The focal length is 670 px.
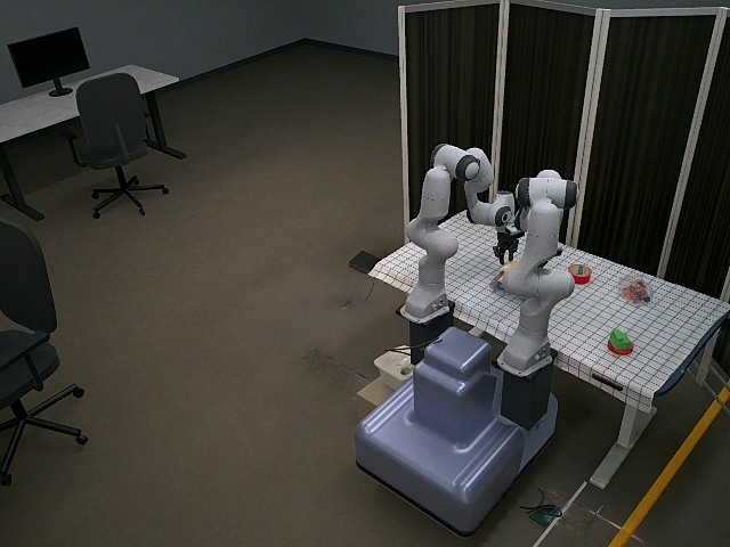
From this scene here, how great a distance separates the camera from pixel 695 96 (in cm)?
312.3

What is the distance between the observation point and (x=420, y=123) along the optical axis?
11.799 feet

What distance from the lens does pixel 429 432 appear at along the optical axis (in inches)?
109.65

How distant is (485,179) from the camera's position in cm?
268.4

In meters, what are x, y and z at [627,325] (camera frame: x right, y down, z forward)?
(1.084, 0.214, 2.750)

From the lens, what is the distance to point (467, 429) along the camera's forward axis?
2.708 metres

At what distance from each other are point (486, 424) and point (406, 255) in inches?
36.07

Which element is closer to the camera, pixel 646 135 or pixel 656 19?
pixel 656 19

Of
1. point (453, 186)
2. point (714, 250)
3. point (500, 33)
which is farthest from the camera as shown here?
point (453, 186)

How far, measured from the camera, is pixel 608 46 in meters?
3.052

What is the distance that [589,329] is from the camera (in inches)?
107.88

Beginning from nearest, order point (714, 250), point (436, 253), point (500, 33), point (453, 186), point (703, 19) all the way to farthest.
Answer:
point (436, 253)
point (703, 19)
point (714, 250)
point (500, 33)
point (453, 186)

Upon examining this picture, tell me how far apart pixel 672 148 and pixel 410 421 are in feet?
6.121

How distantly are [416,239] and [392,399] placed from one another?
731 millimetres

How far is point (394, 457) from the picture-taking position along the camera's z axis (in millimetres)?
2726

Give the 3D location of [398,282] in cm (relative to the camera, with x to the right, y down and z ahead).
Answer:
(15.9, 4.0, 314.7)

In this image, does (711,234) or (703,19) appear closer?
(703,19)

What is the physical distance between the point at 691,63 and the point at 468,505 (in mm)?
2205

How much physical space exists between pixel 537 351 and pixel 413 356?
0.710 meters

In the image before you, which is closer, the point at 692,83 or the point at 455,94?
the point at 692,83

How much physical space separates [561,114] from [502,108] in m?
0.365

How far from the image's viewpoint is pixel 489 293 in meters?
2.985

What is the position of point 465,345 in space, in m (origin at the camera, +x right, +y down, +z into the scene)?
(0.402, 0.289, 2.657)
